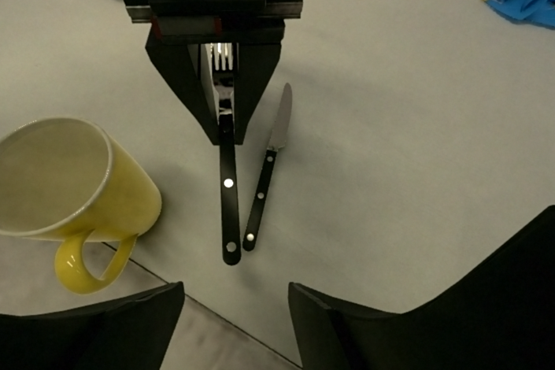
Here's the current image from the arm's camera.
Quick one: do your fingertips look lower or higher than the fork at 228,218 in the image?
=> lower
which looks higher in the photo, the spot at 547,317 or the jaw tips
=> the jaw tips
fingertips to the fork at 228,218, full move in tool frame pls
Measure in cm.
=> 0.8 centimeters to the left; 1.4 centimeters up; 4.1 centimeters forward
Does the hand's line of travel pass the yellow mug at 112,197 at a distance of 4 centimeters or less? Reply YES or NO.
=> NO
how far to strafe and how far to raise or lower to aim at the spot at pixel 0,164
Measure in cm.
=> 15.7 centimeters to the left; 5.3 centimeters up
